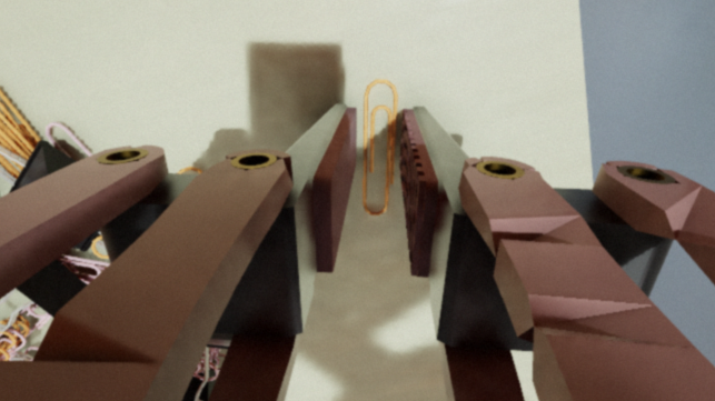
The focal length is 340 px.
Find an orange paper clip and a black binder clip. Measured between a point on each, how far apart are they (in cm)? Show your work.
Orange paper clip: at (388, 168), depth ~ 11.4 cm
Black binder clip: at (40, 166), depth ~ 10.7 cm
Offset in the image plane ~ 11.0 cm
Depth offset = 11.4 - 10.7 = 0.7 cm
Distance = sqrt(offset in the image plane**2 + depth offset**2) = sqrt(11.0**2 + 0.7**2) = 11.0 cm
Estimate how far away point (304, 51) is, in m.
0.10
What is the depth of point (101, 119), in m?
0.12
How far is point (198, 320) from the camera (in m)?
0.02
